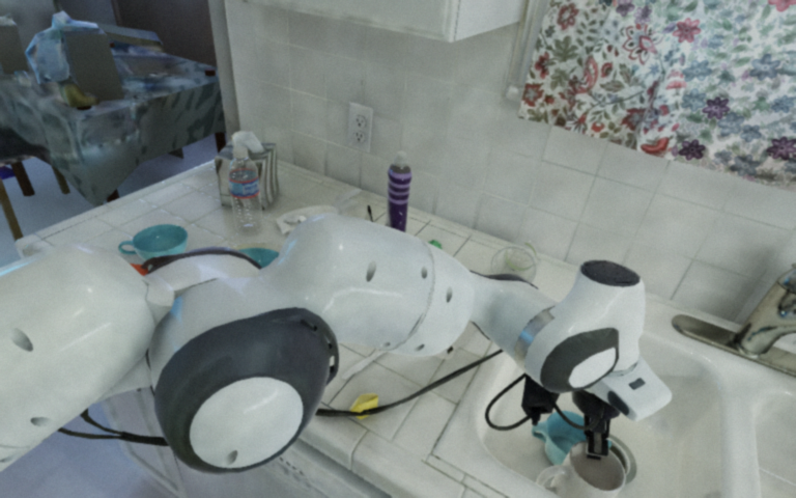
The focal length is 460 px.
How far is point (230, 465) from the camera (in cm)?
28.9
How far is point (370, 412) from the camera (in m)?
0.670
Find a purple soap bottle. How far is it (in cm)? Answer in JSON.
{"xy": [400, 176], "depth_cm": 89.6}
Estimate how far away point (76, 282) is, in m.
0.278
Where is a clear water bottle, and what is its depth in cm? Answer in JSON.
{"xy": [240, 178], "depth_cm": 95.7}
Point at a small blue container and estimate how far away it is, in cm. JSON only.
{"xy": [152, 245], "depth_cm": 95.7}
